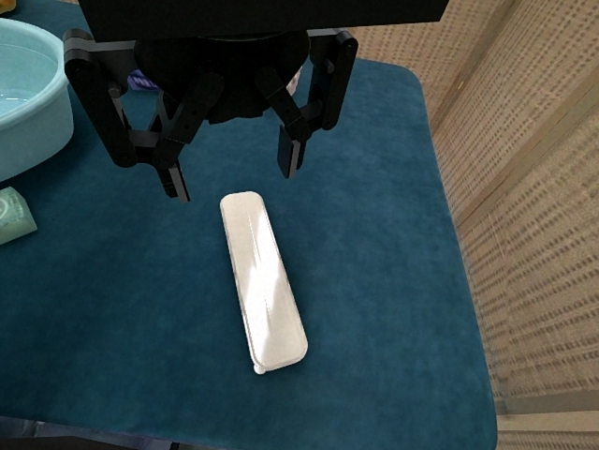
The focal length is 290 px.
measured depth of the surface at column 62, row 109: 35.8 centimetres
the surface at column 392, row 37 to the beige long case at column 245, row 223 depth separation: 55.4 centimetres
the surface at column 122, row 150 camera distance: 15.2 centimetres
Euclidean the surface at column 548, row 337–the beige long case at column 245, row 223: 73.2 centimetres
